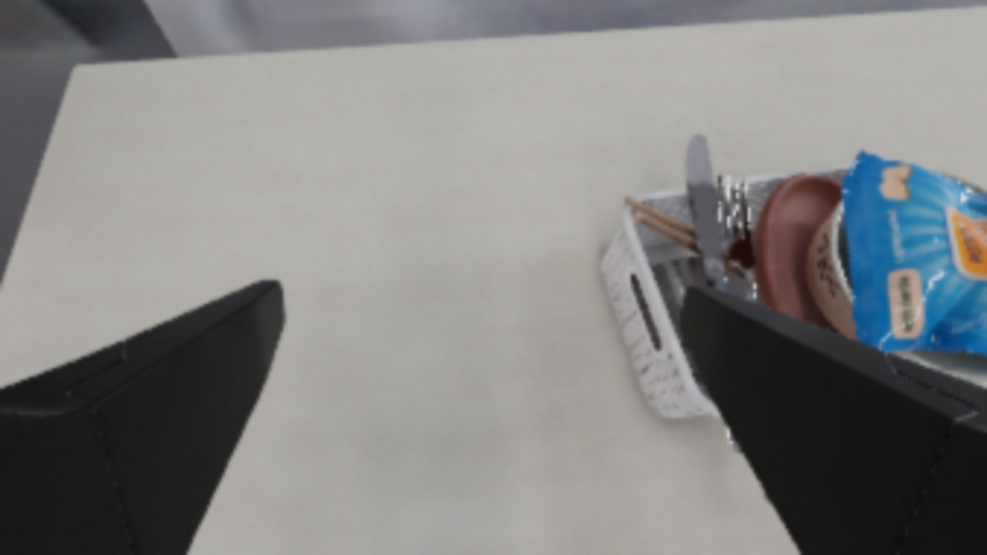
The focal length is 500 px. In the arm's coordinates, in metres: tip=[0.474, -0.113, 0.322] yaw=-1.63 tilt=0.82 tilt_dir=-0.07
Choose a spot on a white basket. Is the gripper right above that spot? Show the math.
White basket: pixel (614, 276)
Going straight down, the gripper lands at: (450, 425)
Error right in the image ≈ 0.126 m
Error up in the image ≈ 0.108 m
Image right, in the arm's axes = (cos(yaw), sin(yaw)) = (cos(-1.63), sin(-1.63)) = (-0.059, -0.998)
Image up, in the arm's axes = (-sin(yaw), cos(yaw)) = (0.998, -0.059)
Move = error right × image right + error up × image up = 0.126 × (-0.059, -0.998) + 0.108 × (0.998, -0.059) = (0.100, -0.132) m
Goal = tip + move = (0.474, -0.113) + (0.100, -0.132) = (0.574, -0.245) m
Length of the move = √(0.100² + (-0.132)²) = 0.166 m
Lined up (within 0.02 m)? 0.166 ≥ 0.02, so no
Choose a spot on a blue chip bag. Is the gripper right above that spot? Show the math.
Blue chip bag: pixel (921, 267)
Going straight down, the gripper lands at: (450, 425)
Error right in the image ≈ 0.244 m
Error up in the image ≈ 0.072 m
Image right, in the arm's axes = (cos(yaw), sin(yaw)) = (cos(-1.63), sin(-1.63)) = (-0.059, -0.998)
Image up, in the arm's axes = (-sin(yaw), cos(yaw)) = (0.998, -0.059)
Move = error right × image right + error up × image up = 0.244 × (-0.059, -0.998) + 0.072 × (0.998, -0.059) = (0.057, -0.248) m
Goal = tip + move = (0.474, -0.113) + (0.057, -0.248) = (0.531, -0.361) m
Length of the move = √(0.057² + (-0.248)²) = 0.254 m
Lined up (within 0.02 m)? 0.254 ≥ 0.02, so no
